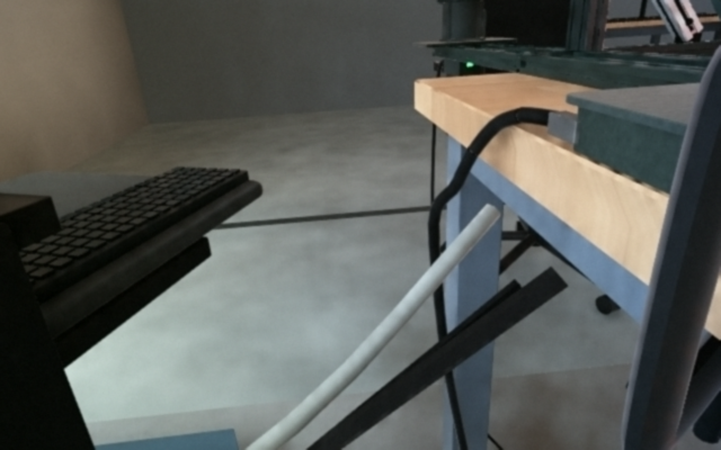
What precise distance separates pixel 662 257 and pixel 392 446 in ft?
3.201

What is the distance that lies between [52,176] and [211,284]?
2.794 ft

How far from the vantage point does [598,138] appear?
17.4 cm

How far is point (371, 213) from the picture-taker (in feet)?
7.121

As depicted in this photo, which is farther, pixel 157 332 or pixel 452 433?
pixel 157 332

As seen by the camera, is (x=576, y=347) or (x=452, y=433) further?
(x=576, y=347)

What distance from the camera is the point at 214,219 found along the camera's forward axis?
0.609 m

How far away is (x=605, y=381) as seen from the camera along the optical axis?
1.089 metres

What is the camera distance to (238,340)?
1322mm

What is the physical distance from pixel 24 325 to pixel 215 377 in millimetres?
915

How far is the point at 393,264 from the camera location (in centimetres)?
168.8

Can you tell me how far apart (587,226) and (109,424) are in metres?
1.191

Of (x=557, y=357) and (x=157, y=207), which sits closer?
(x=157, y=207)

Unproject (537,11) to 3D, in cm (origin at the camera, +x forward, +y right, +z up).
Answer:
(150.7, 58.3, 70.2)

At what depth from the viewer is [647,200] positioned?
14.8cm

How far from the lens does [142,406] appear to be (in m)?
1.102

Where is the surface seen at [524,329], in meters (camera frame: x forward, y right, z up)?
(1.293, 0.463, -0.294)

